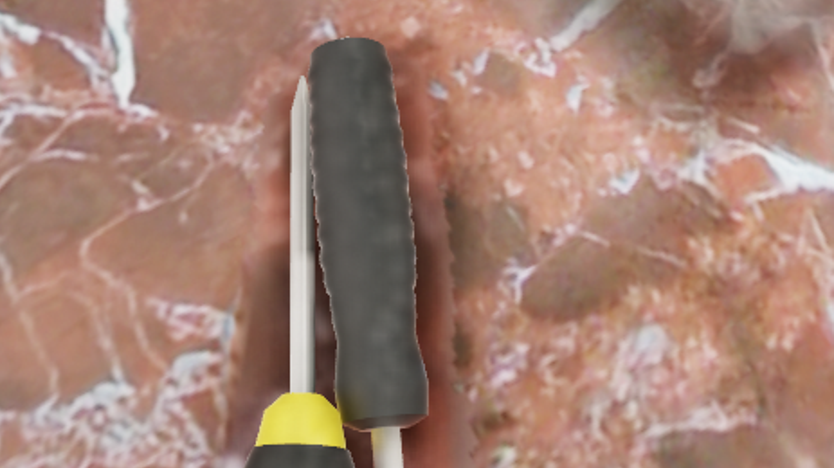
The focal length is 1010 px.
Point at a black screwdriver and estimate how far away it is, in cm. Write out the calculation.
Position in the image: (343, 143)
Opposite edges: (335, 368), (423, 360)
Apparent size = sqrt((423 - 335)^2 + (368 - 360)^2) = 88 px
True size: about 1.7 cm
Distance from the camera = focal length * true size / apparent size = 1010 * 1.7 / 88 = 19.5 cm
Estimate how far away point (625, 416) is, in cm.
19.7
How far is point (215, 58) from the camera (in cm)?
22.5
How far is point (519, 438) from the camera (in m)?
0.197
